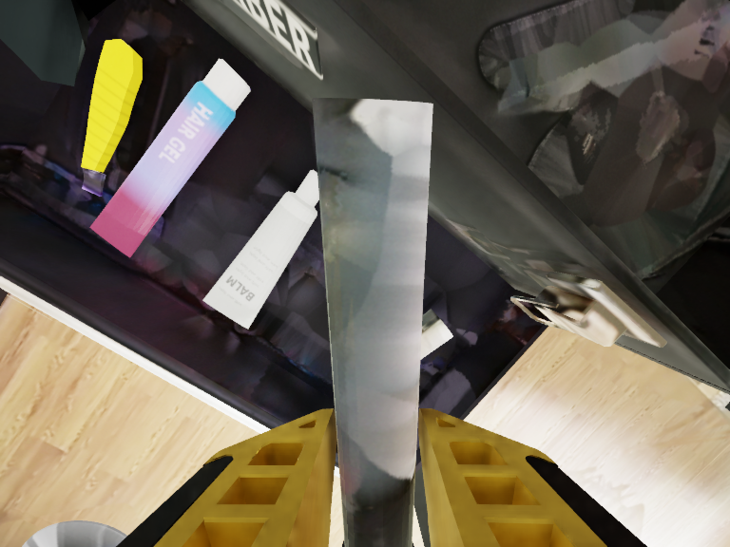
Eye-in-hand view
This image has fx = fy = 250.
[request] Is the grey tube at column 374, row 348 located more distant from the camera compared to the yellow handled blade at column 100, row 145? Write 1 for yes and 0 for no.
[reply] 0
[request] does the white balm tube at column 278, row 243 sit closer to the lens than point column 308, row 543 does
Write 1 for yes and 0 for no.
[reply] 0
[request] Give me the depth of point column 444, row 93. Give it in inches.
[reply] Approx. 3.3 inches
